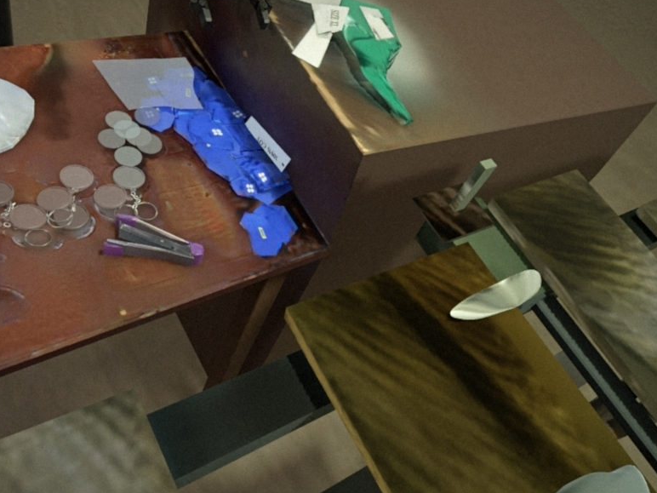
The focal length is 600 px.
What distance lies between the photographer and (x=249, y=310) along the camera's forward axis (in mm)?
998

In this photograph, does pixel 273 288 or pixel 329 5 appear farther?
pixel 273 288

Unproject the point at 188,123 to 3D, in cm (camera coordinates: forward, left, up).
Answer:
(91.2, 21.3, 18.8)

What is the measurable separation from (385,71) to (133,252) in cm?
40.6

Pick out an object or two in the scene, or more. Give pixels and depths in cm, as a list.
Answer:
- thin translucent sheet (170, 86): 94.3 cm
- green cloth (372, 60): 80.4 cm
- keychain (71, 176): 79.5 cm

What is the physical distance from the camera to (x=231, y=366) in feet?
3.833

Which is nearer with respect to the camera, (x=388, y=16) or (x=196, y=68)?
(x=388, y=16)

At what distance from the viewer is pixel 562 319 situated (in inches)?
24.70

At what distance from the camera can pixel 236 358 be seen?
114.0 cm

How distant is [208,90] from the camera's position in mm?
975

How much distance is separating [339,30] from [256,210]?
0.914 feet

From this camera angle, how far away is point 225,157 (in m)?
0.903

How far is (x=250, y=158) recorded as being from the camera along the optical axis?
0.915 metres

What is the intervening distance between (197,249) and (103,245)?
113 mm

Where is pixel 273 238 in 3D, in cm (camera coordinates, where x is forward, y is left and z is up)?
(84.5, 7.7, 1.1)

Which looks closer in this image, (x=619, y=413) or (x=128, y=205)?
(x=619, y=413)

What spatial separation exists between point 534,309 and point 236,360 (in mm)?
668

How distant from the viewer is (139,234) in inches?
29.92
